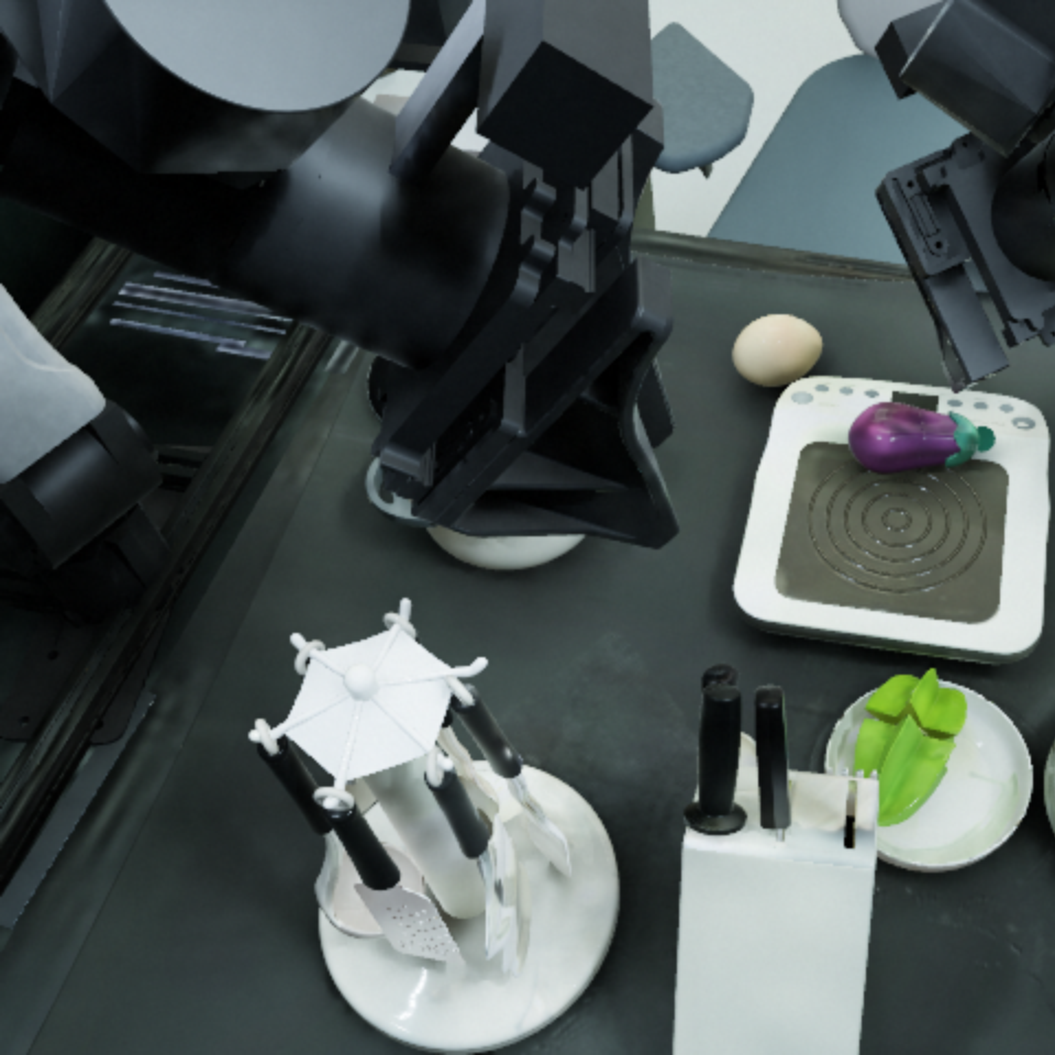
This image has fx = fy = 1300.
How long is the purple eggplant at its longest point?
(a) 4.2 cm
(b) 8.1 cm
Answer:
(b) 8.1 cm
Jaw opening for the purple eggplant?
(a) 10.8 cm
(b) 5.9 cm
(c) 3.2 cm
Answer:
(c) 3.2 cm
How long would a straight line from the purple eggplant seen at (x=891, y=442) to the egg seen at (x=779, y=339) be?
(a) 11.7 cm
(b) 7.3 cm
Answer:
(a) 11.7 cm
Which is farther from the spot the photo was taken from, the perforated kitchen utensil seen at (x=376, y=897) or the egg seen at (x=779, y=339)?
(a) the egg
(b) the perforated kitchen utensil
Answer:
(a) the egg
